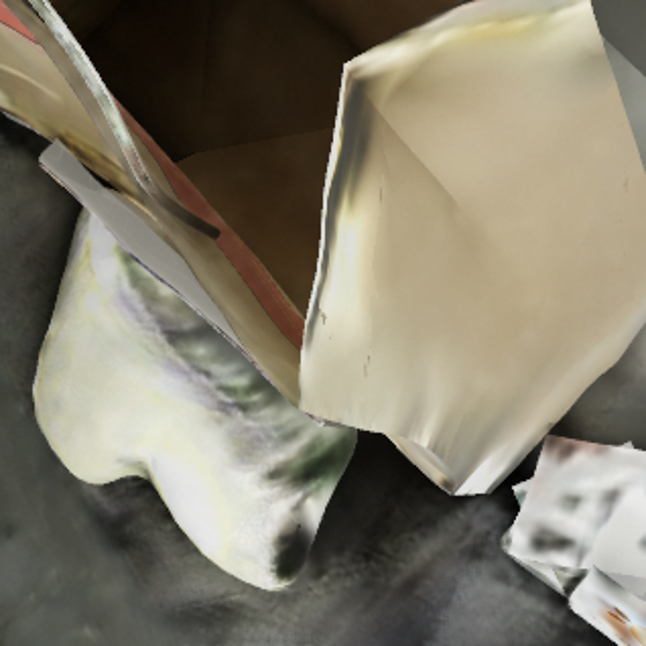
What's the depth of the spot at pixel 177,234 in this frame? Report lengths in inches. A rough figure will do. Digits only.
30
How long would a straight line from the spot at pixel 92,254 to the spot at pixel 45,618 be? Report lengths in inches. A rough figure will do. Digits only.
6
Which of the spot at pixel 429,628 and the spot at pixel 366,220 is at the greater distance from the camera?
spot at pixel 429,628
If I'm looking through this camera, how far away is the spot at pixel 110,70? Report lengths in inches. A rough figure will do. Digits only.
43
